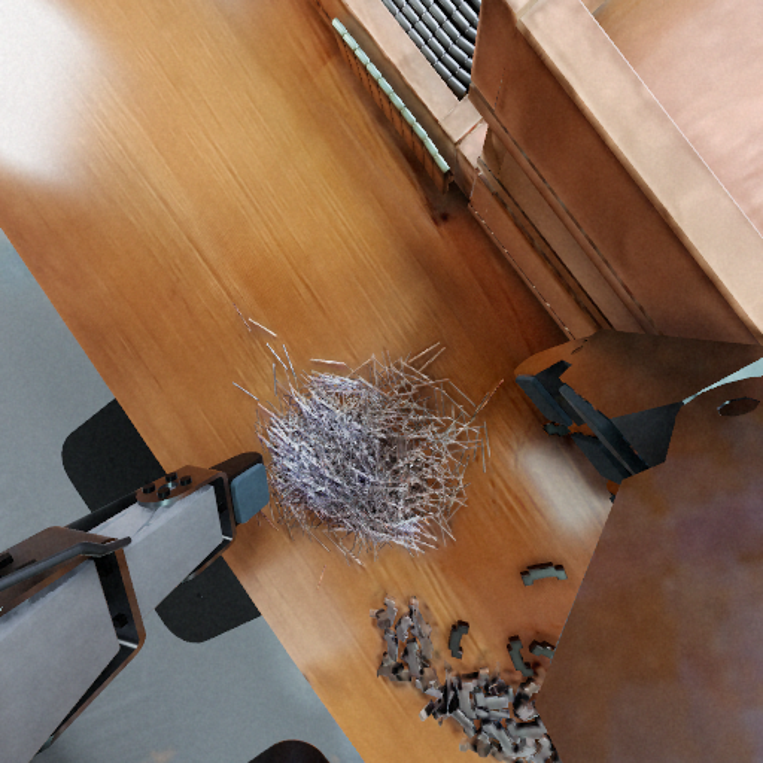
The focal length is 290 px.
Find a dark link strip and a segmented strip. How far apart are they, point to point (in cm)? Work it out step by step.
Dark link strip: at (440, 49), depth ≈ 11.1 cm
Segmented strip: at (423, 151), depth ≈ 12.7 cm
Offset across the image ≈ 2.6 cm
Depth offset = 12.7 - 11.1 = 1.6 cm
Straight-line distance = sqrt(offset across the image^2 + depth offset^2) = sqrt(2.6^2 + 1.6^2) = 3.1 cm
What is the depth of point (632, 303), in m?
0.080
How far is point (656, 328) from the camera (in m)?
0.079
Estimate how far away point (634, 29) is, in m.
0.068
